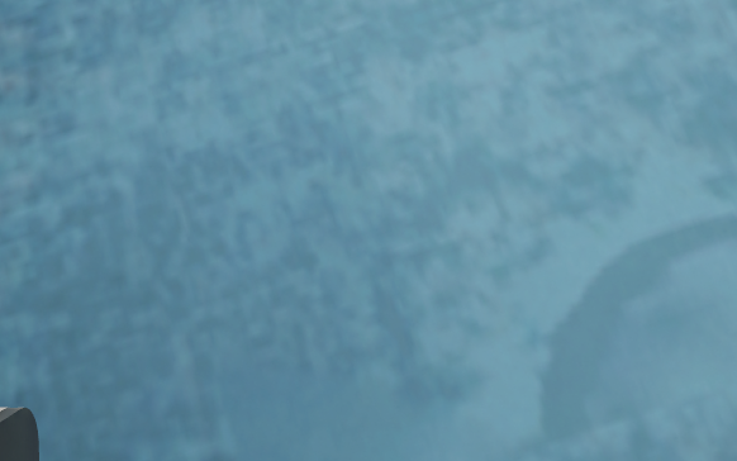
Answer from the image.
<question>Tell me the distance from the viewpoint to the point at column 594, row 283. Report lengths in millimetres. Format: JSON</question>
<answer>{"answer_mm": 247}</answer>
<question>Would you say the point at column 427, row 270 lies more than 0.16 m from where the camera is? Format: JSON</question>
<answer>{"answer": true}</answer>
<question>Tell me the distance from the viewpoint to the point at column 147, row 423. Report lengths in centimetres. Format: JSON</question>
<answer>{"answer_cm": 24.8}</answer>
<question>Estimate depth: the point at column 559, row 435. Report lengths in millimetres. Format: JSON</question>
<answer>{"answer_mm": 236}</answer>
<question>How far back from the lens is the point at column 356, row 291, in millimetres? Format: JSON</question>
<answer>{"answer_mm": 253}</answer>
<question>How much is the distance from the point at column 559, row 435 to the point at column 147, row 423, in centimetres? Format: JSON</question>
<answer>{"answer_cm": 9.3}</answer>
